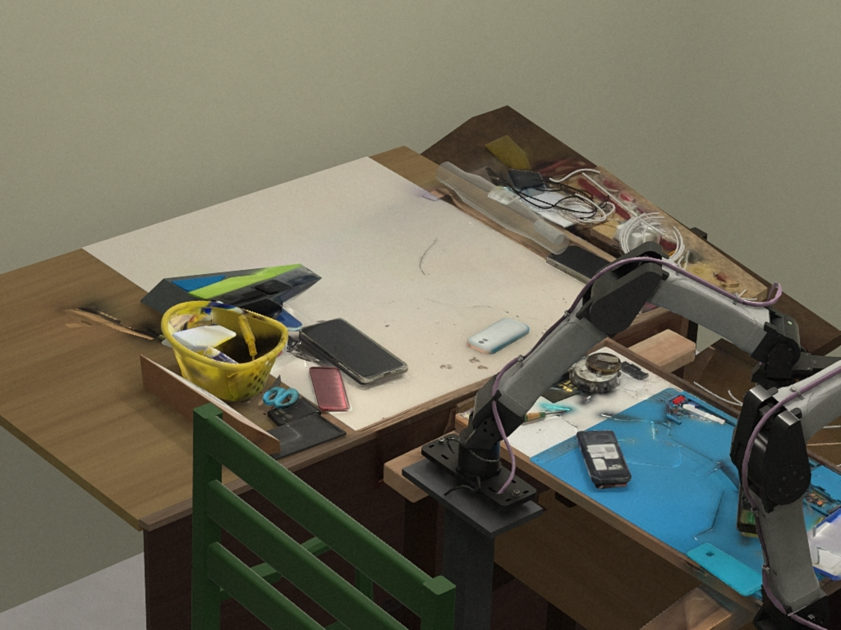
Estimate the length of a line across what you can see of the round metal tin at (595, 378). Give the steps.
True size ≈ 7.0 cm
Edge pixels: (574, 368), (613, 386)
Size in pixels = √((613 − 574)² + (386 − 368)²) = 43 px
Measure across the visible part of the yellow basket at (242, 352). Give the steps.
True size ≈ 18.4 cm
Edge pixels: (161, 330), (272, 367)
Size in pixels = √((272 − 161)² + (367 − 330)²) = 117 px
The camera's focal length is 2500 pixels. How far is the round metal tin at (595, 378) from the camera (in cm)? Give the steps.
Depth = focal length × true size / size in pixels = 2500 × 7.0 / 43 = 407.0 cm
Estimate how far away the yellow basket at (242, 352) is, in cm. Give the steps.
Depth = focal length × true size / size in pixels = 2500 × 18.4 / 117 = 393.2 cm
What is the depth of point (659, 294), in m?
3.562
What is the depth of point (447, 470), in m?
3.784
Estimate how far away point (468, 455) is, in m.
3.737
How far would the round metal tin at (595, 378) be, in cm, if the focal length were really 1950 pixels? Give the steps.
Depth = focal length × true size / size in pixels = 1950 × 7.0 / 43 = 317.4 cm
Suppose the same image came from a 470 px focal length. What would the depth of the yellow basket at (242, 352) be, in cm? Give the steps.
Depth = focal length × true size / size in pixels = 470 × 18.4 / 117 = 73.9 cm
